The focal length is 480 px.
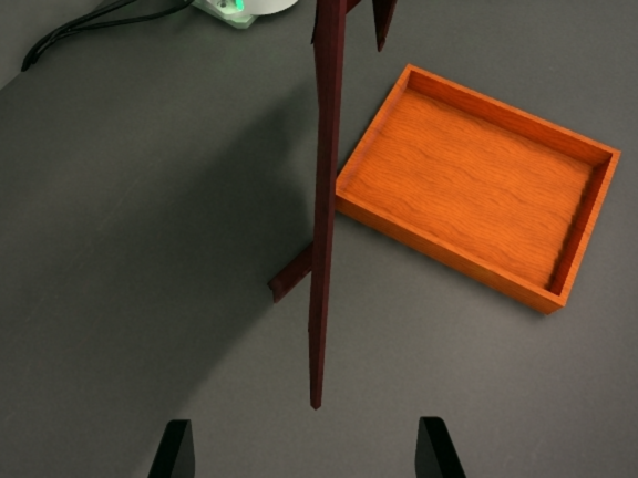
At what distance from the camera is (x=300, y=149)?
64.0 cm

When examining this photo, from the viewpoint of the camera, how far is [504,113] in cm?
63.2

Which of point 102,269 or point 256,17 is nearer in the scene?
point 102,269

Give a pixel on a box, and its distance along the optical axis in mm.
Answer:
(470, 146), 643 mm

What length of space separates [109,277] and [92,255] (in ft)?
0.12

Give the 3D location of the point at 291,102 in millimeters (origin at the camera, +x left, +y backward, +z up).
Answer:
(39, -671, 192)

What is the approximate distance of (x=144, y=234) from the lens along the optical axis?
58.7cm

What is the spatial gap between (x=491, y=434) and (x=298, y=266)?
0.27 m

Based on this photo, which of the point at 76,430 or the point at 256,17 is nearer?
the point at 76,430

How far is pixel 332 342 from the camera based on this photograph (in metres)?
0.54

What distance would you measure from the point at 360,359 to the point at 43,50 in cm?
63.0

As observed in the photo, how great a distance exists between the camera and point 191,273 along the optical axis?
568 millimetres

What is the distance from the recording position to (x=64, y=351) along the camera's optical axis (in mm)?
528

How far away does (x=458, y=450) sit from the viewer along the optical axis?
0.50 metres

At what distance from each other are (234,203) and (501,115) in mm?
368

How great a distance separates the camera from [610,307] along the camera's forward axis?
1.857ft

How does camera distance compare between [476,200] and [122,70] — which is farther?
[122,70]

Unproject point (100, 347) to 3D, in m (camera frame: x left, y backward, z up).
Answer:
(0.248, -0.531, -0.124)
